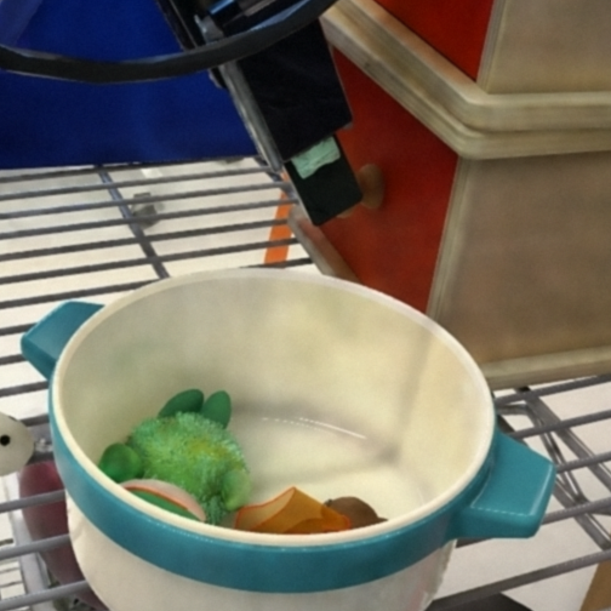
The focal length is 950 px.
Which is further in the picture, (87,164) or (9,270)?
(9,270)

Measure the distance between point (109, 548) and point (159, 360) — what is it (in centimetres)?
9.0

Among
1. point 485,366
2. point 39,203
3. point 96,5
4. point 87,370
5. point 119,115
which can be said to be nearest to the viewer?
point 87,370

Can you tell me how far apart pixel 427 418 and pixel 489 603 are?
639 millimetres

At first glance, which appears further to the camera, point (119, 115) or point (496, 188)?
point (119, 115)

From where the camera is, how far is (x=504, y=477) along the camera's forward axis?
0.255m

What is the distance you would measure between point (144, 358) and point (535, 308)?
0.503ft

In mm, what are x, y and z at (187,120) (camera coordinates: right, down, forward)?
(-64, -99, 515)

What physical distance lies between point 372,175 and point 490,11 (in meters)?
0.096

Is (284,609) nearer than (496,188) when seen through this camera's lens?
Yes

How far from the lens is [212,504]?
283 mm

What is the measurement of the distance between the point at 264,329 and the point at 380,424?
5.3cm

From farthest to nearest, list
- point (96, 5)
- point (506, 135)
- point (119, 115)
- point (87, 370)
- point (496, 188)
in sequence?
point (119, 115) > point (96, 5) > point (496, 188) > point (506, 135) > point (87, 370)

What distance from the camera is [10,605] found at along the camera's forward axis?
0.269 m

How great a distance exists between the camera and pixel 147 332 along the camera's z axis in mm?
312

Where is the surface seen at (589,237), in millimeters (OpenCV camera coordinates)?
(105, -25, 362)

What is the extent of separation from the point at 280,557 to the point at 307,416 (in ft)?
0.423

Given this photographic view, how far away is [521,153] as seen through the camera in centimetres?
32.0

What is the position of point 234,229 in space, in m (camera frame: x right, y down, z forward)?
(-0.036, -0.038, 0.476)

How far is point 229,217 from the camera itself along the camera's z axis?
79.73 inches

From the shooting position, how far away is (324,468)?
32.8 centimetres

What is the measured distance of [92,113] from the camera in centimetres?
49.4

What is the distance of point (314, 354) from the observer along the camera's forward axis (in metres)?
0.336
